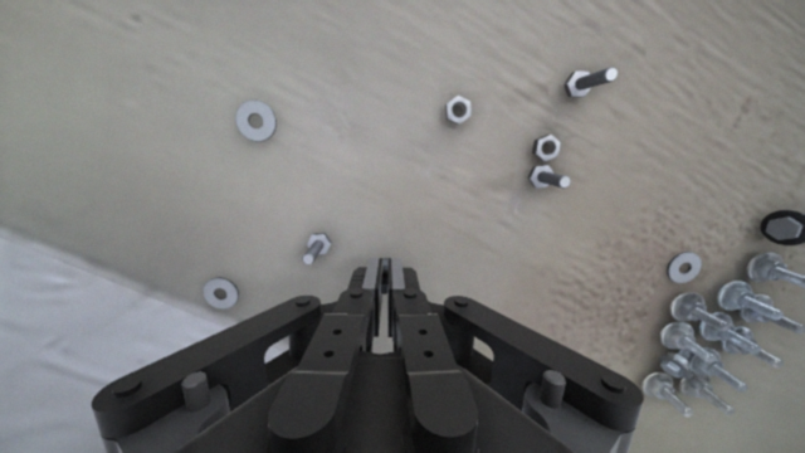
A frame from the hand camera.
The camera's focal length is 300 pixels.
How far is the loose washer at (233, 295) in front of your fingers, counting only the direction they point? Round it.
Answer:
About 3 cm along the axis.
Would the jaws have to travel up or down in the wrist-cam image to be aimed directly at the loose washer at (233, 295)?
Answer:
Down, toward the loose washer at (233, 295).
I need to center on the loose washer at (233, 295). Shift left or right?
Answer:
I'm going with left.
